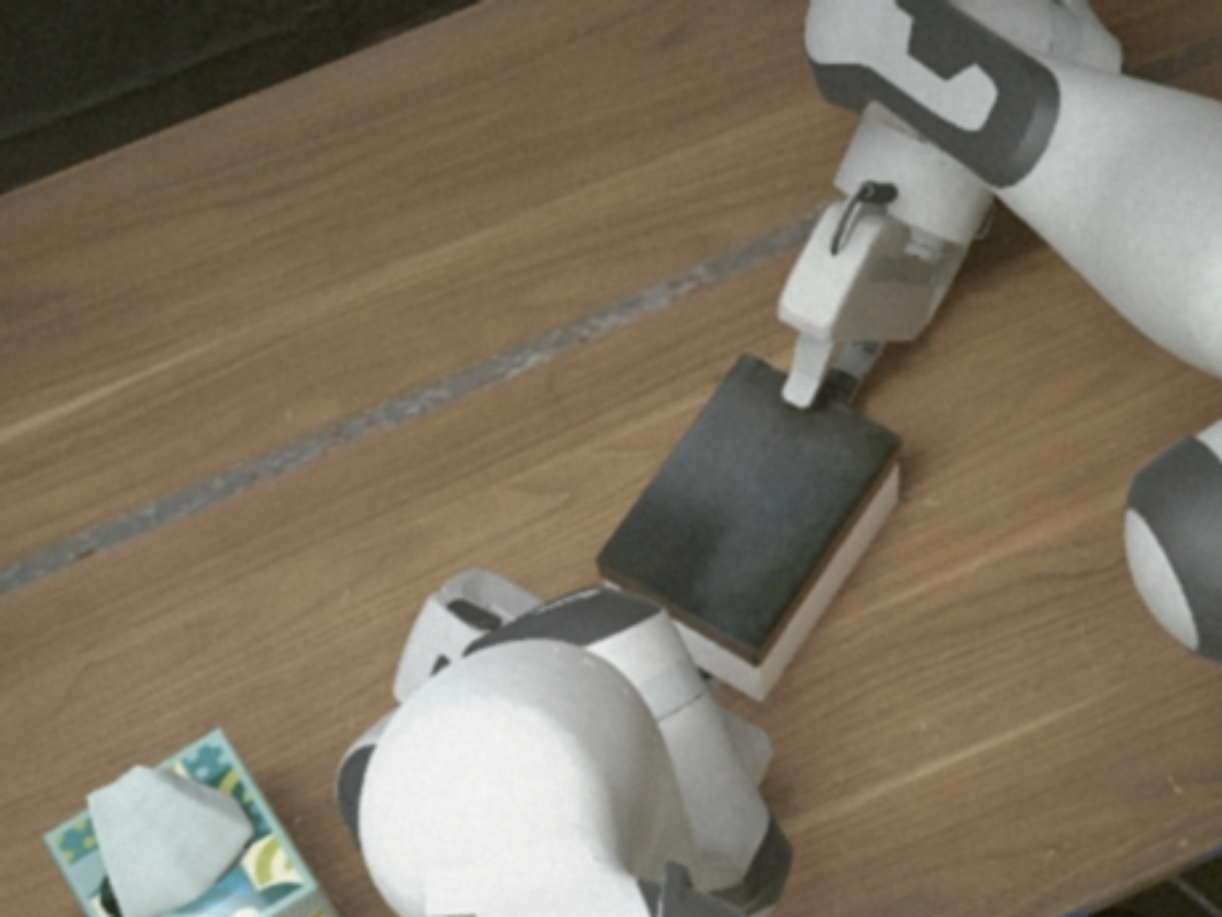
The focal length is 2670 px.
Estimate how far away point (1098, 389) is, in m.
1.66
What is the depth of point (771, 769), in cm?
157.3
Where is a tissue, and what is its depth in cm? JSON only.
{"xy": [155, 822], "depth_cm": 139.9}
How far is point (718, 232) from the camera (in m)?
1.73
